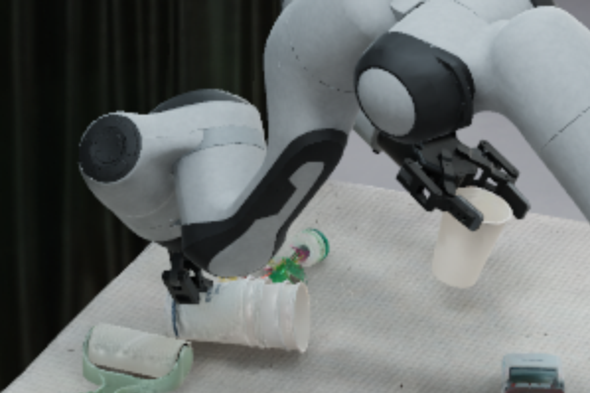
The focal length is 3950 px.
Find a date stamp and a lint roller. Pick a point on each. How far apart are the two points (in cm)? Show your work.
Date stamp: pixel (541, 386), depth ≈ 404.8 cm
Lint roller: pixel (148, 346), depth ≈ 406.9 cm
Difference in the image plane ≈ 40.5 cm
Depth difference = 406.9 - 404.8 = 2.1 cm
Straight-line distance = sqrt(difference in the image plane^2 + depth difference^2) = sqrt(40.5^2 + 2.1^2) = 40.6 cm
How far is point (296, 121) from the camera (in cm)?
370.1
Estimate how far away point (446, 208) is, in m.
4.169
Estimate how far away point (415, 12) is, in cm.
356.1
